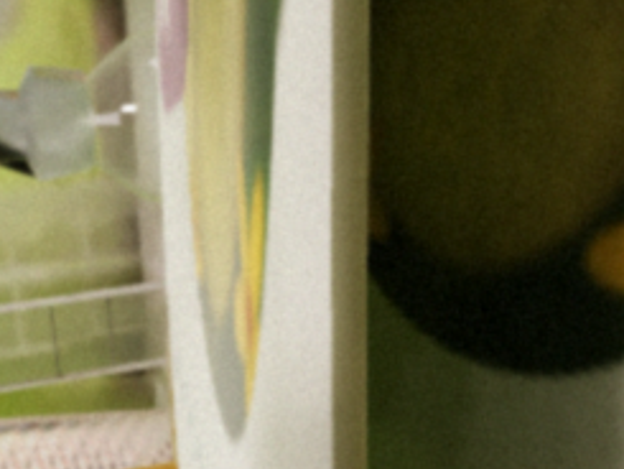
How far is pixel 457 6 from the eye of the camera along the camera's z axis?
13.1 centimetres

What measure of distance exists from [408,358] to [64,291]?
521mm

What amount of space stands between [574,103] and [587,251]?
1.8cm

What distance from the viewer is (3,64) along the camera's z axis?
1.971 feet

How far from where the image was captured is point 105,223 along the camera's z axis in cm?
63.7

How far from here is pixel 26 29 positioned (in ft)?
1.987

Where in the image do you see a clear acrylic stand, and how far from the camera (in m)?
(19, 358), 0.524 m

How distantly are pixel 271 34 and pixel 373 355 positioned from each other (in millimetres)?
109

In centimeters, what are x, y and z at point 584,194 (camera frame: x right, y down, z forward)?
(3.2, -0.4, 10.7)

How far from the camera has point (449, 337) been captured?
0.444 feet

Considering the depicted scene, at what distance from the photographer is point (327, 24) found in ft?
0.176

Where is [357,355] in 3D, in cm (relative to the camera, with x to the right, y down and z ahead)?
(0.3, 0.8, 5.6)

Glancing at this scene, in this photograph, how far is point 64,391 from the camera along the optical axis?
0.633 m

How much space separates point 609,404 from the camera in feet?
0.339

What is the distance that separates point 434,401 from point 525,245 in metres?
0.035
